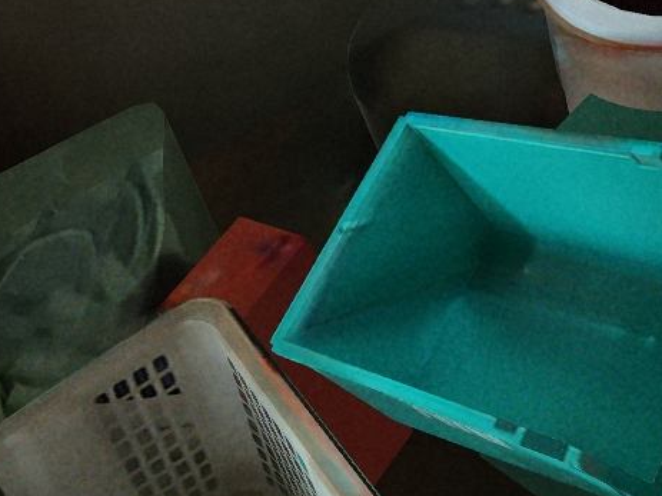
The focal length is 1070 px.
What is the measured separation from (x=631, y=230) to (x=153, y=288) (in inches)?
14.33

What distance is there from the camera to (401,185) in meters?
0.637

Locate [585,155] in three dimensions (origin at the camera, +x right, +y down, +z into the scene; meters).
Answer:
(0.132, -0.048, 0.562)

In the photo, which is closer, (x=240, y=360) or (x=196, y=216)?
(x=240, y=360)

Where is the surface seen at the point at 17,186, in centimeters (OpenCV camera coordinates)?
(-26.0, -5.1, 88.2)

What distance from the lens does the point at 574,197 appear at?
1.994 ft

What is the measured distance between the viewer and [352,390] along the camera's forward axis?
629 millimetres

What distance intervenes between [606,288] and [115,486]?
12.62 inches

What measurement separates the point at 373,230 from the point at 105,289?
10.32 inches

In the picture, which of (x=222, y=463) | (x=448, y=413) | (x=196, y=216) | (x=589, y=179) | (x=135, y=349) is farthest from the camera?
(x=196, y=216)

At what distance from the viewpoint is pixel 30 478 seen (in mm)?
621

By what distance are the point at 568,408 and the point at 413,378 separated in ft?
0.342

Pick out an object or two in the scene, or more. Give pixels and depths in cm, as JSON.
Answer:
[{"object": "teal plastic bin", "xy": [525, 303], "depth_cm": 66.2}]

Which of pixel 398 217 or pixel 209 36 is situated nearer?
pixel 398 217

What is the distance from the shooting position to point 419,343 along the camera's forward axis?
0.671m

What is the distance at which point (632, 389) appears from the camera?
59.5 centimetres

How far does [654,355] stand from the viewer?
0.599m

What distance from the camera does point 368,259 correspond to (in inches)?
24.75
